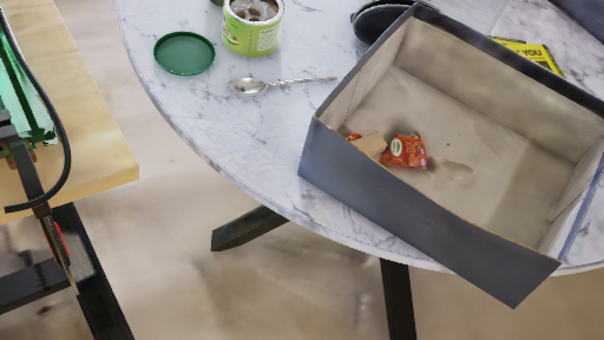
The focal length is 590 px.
Going straight from the nut tin @ (x=254, y=33) to the teaspoon @ (x=238, y=86) covers 78 mm.
The depth of the green round lid @ (x=183, y=56) is 845 mm.
The Euclidean distance from the spot at (x=196, y=36) to the green round lid @ (x=183, y=56) measures 44 mm.
The real-world distance between the red sachet @ (x=396, y=159) and the box @ (x=520, y=112) is approximately 201 mm.
From the spot at (x=453, y=46) to the red packet @ (x=415, y=142) it is 146 mm.
